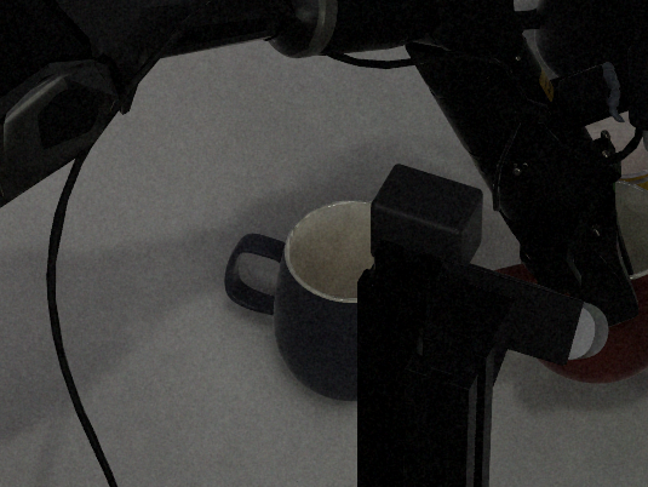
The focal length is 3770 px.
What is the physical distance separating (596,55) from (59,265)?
35.4cm

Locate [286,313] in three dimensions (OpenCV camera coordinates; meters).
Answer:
(-0.021, 0.039, 2.127)

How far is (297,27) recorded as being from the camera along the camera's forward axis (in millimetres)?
1873

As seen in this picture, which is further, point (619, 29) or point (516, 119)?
point (619, 29)

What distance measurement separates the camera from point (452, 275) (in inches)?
65.99

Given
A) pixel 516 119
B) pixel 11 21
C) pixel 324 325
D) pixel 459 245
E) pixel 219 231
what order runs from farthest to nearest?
pixel 219 231 → pixel 324 325 → pixel 516 119 → pixel 11 21 → pixel 459 245

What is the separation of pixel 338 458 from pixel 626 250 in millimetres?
202

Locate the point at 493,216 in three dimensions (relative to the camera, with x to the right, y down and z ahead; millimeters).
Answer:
(102, -16, 2260)

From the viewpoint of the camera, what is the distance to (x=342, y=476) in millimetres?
2124

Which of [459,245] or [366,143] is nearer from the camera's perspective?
[459,245]

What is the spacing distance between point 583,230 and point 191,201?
358 mm

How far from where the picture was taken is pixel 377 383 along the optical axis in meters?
1.712

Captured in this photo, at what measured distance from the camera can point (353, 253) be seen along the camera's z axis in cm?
218.6

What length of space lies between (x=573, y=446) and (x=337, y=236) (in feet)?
0.597

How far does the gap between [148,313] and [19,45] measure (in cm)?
45.4

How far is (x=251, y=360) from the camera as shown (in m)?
2.183

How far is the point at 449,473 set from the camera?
1.666m

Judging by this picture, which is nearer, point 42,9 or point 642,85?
point 42,9

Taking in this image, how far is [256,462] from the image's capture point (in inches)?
83.91

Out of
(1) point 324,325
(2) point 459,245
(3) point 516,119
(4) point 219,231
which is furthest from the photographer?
(4) point 219,231

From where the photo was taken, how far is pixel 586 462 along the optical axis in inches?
83.85

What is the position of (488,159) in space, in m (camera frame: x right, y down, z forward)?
(0.087, -0.044, 1.983)

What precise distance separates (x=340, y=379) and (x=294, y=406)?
0.041 meters
